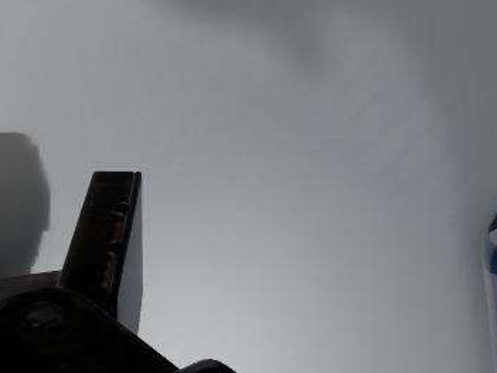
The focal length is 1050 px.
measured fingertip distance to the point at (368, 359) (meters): 0.202
